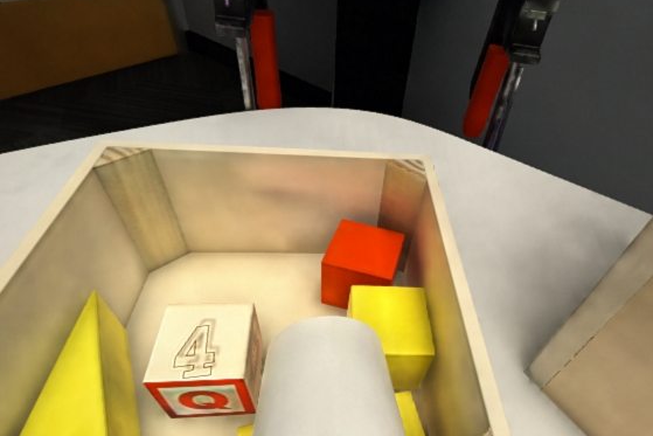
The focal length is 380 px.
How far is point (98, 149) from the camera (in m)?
0.14
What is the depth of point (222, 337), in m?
0.13
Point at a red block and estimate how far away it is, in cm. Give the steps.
Location: (381, 248)
Opposite edges: (322, 258), (395, 276)
Size in pixels = √((395 − 322)² + (276 − 258)²) = 75 px
Real size ≈ 3.1 cm
Distance from the camera = focal length × real size ÷ size in pixels = 380 × 3.1 ÷ 75 = 15.7 cm
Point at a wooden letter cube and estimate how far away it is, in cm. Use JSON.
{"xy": [210, 381], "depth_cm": 11.8}
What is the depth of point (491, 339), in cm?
17.7
